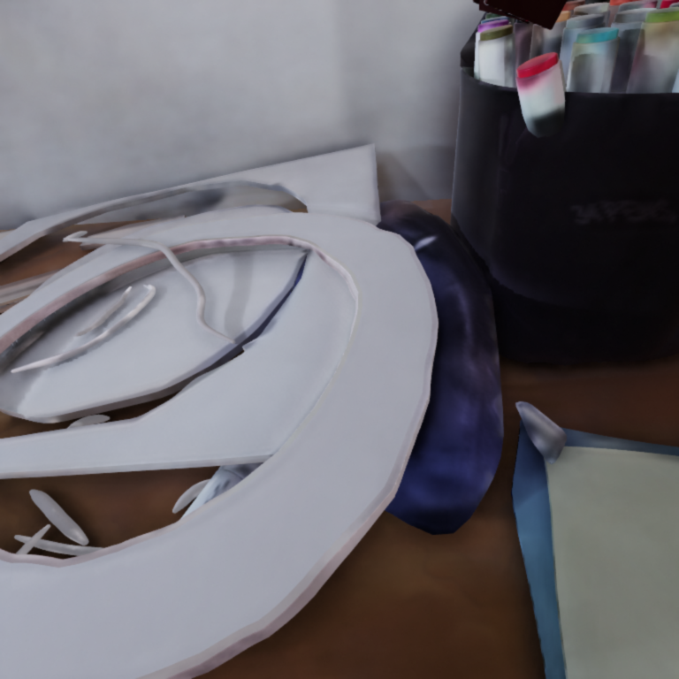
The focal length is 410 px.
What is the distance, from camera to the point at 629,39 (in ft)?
0.52

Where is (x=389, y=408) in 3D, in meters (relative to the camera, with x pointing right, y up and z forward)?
(0.017, -0.024, 0.142)

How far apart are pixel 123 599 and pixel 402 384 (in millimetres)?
105

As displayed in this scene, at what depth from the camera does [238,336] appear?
21.3 cm

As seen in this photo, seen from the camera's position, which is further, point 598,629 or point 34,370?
point 34,370

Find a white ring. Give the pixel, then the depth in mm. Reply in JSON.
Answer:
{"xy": [269, 541], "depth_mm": 116}

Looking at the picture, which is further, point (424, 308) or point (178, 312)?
point (178, 312)

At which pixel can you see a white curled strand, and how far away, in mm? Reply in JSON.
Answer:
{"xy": [146, 299], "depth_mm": 250}

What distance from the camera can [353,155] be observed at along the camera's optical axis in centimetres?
33.9

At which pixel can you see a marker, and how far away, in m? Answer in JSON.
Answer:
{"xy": [530, 80], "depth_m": 0.146}

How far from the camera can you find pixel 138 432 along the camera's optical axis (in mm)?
165

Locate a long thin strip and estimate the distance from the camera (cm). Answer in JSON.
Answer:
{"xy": [175, 263], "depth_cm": 24.8}

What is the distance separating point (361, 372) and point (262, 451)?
0.05 meters

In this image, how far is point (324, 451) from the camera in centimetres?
13.4

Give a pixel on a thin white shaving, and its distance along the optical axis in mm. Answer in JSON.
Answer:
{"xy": [52, 545], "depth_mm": 160}

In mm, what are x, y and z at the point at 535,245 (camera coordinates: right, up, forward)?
(84, 40, 177)

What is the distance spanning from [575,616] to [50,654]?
0.482ft

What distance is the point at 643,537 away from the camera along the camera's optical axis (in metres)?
0.14

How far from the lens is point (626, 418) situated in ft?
0.64

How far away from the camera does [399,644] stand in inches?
5.22

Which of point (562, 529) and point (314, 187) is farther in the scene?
point (314, 187)

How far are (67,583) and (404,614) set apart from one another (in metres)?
0.10
